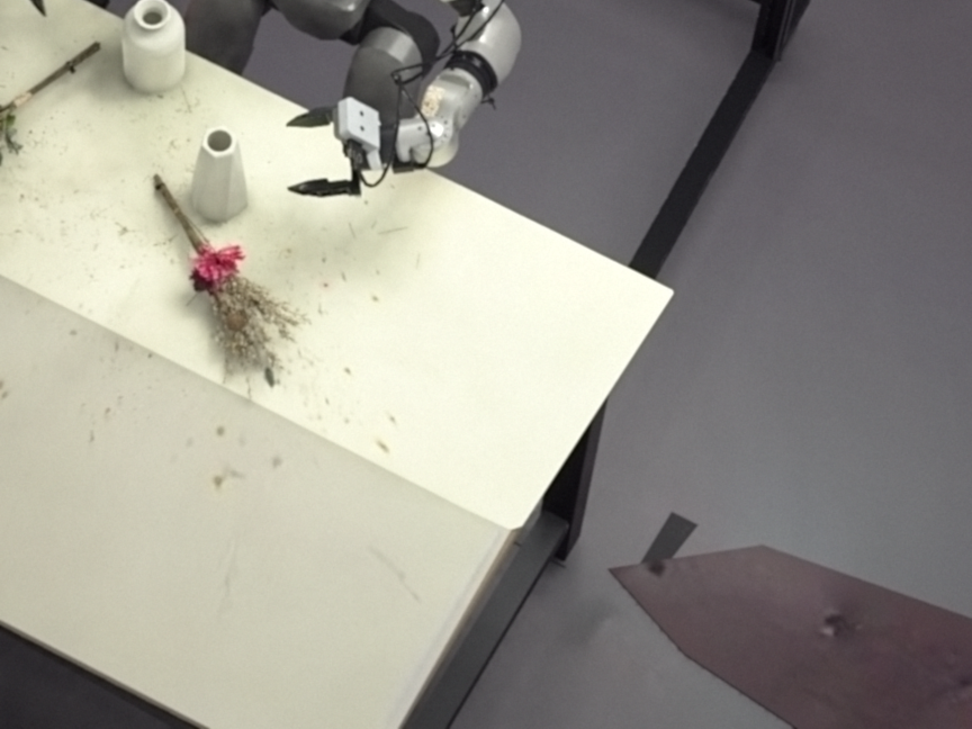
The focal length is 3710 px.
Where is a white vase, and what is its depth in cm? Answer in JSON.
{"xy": [214, 177], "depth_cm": 451.3}
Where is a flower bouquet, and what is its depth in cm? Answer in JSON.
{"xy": [214, 263], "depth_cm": 450.3}
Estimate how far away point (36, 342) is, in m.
4.498
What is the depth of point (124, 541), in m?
4.382
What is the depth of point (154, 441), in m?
4.447
